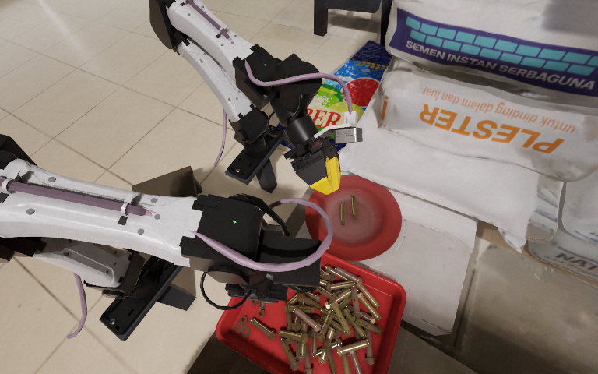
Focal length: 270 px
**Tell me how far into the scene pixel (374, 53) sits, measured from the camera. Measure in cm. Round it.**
128

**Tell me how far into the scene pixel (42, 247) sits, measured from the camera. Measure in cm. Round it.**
31

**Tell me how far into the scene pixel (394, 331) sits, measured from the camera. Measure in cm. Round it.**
48

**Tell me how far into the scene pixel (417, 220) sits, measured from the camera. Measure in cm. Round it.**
67

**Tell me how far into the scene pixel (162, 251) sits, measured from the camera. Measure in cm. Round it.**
25

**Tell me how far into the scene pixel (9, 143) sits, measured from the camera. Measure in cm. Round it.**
24

